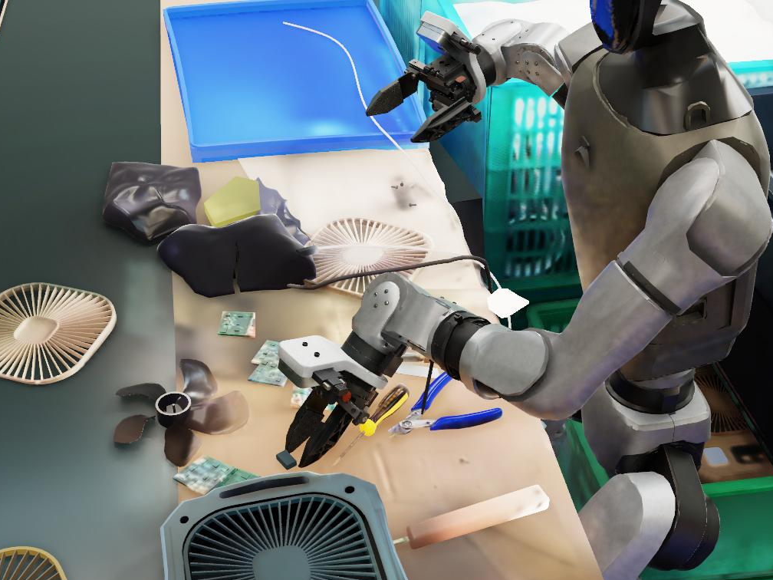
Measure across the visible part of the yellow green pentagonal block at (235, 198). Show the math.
Physical size: about 8.0 cm
Edge pixels: (204, 209), (259, 190)
Size in the image = sqrt((259 - 204)^2 + (209 - 190)^2) = 58 px
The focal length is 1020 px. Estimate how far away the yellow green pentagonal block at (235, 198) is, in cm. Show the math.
Distance = focal length * physical size / size in the image = 1020 * 8.0 / 58 = 140.7 cm
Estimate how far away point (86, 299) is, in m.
1.19
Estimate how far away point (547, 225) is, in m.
1.72
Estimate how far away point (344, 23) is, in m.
1.83
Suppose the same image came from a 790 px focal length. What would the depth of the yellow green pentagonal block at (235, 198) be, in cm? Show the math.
Distance = focal length * physical size / size in the image = 790 * 8.0 / 58 = 109.0 cm
